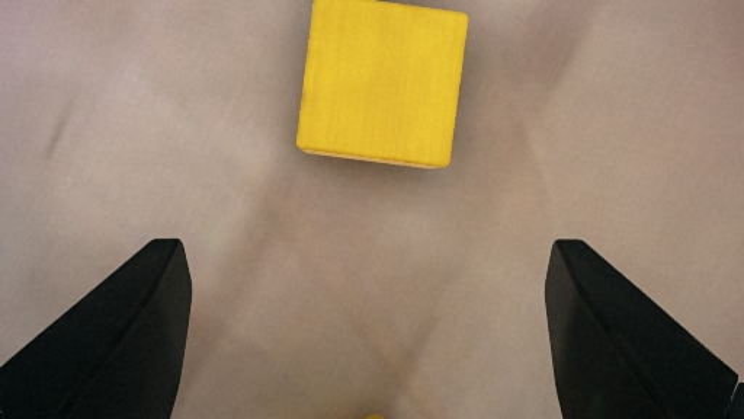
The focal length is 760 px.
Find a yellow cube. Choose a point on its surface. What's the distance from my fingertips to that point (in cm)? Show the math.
Where the fingertips would meet: pixel (366, 274), depth ≈ 11.3 cm
Yellow cube: pixel (366, 105), depth ≈ 14.6 cm
Ahead = object depth - fingertip depth = 14.6 - 11.3 = 3.3 cm
Right of the fingertips ≈ 0.0 cm
Down from the fingertips ≈ -3.0 cm
Distance = √(ahead² + right² + down²) = √(3.3² + 0.0² + (-3.0)²) = 4.5 cm
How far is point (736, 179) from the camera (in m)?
0.179
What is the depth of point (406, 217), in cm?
17.6
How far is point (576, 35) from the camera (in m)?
0.176
